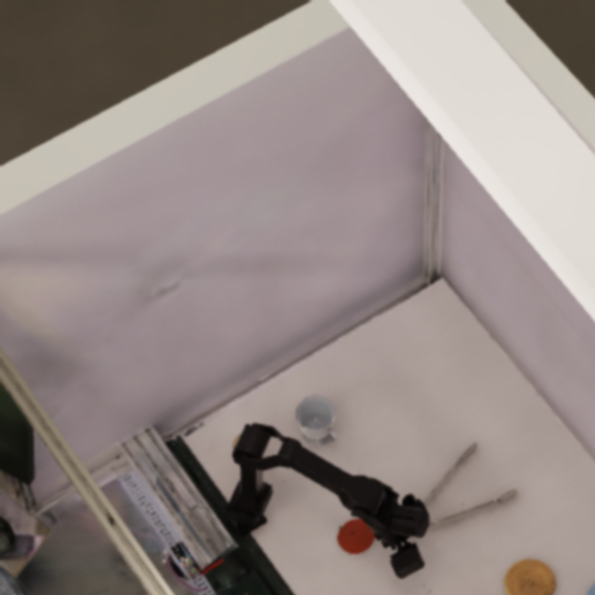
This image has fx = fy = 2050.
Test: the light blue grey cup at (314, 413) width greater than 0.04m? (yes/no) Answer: yes
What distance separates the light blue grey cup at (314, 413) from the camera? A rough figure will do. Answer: 4.5m
